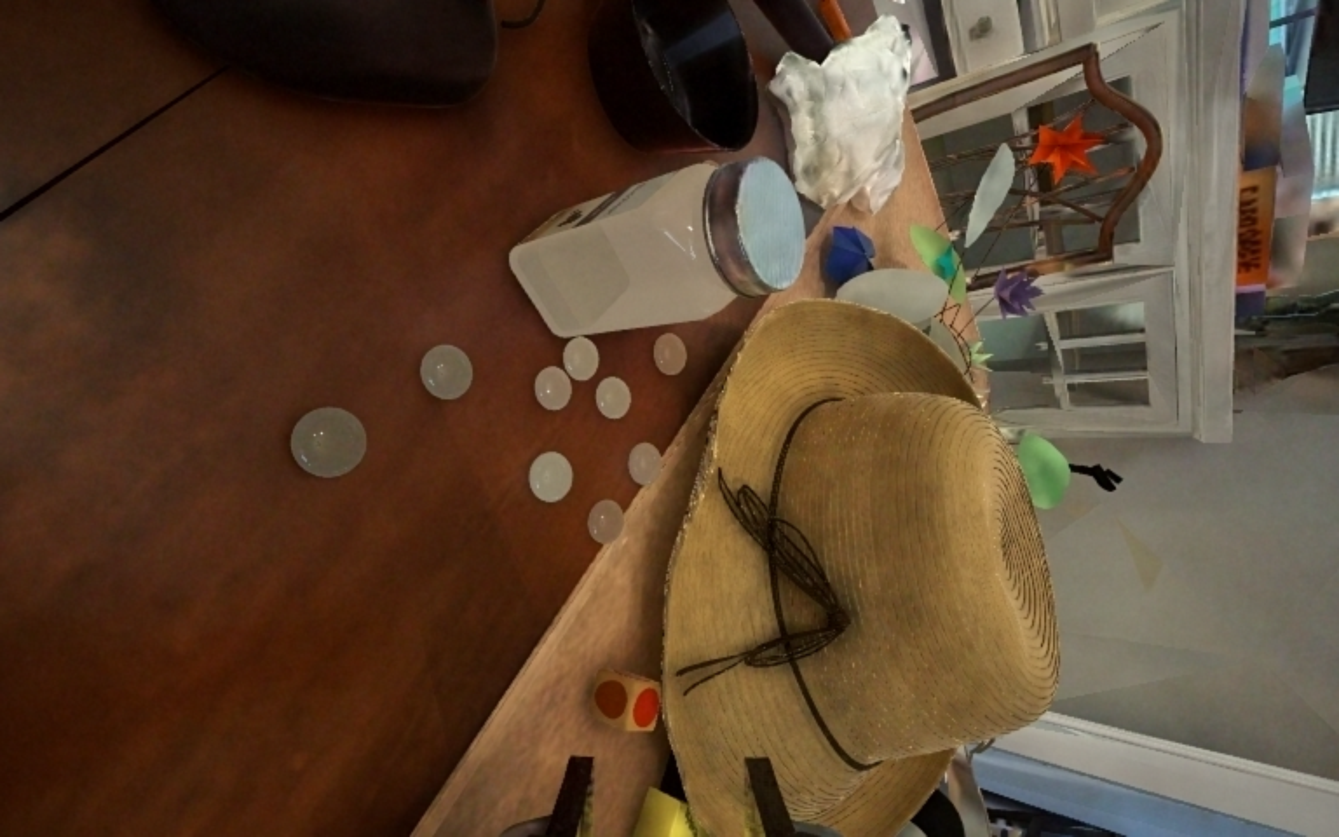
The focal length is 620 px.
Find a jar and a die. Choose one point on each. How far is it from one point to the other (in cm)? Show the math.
Jar: at (625, 285), depth ~ 21.6 cm
Die: at (626, 700), depth ~ 25.6 cm
Offset in the image plane ~ 16.4 cm
Depth offset = 25.6 - 21.6 = 4.0 cm
Total distance = sqrt(offset in the image plane**2 + depth offset**2) = sqrt(16.4**2 + 4.0**2) = 16.9 cm
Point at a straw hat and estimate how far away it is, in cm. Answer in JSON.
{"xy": [827, 515], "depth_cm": 29.9}
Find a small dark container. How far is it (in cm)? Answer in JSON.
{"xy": [684, 81], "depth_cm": 32.0}
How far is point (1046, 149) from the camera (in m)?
0.472
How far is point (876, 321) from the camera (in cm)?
36.3
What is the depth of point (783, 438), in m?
0.347
